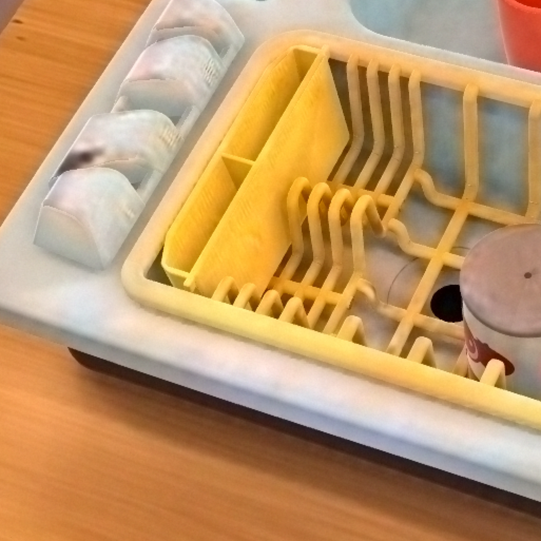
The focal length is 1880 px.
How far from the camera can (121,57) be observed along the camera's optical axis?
718mm

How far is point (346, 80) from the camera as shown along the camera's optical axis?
715mm

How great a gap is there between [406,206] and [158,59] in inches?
4.48

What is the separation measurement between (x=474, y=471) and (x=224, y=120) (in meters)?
0.167

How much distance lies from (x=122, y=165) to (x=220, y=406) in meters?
0.100

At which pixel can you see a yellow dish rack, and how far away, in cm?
(249, 159), 69.2 cm

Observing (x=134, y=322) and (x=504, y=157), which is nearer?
(x=134, y=322)

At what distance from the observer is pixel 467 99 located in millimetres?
679

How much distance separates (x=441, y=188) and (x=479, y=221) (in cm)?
2.2

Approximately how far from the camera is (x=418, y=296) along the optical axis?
68.9 cm

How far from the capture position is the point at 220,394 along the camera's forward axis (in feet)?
2.067

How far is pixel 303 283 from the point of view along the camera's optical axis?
2.246 ft

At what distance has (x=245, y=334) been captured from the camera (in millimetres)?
632

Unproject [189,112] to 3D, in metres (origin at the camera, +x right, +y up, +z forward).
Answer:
(-0.030, 0.058, 0.691)

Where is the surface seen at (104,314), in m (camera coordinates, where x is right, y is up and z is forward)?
(-0.057, -0.015, 0.647)

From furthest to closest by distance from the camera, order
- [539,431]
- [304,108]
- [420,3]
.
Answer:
[420,3], [304,108], [539,431]

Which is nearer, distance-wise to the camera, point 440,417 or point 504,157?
point 440,417

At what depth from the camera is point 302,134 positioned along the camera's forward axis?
27.22 inches
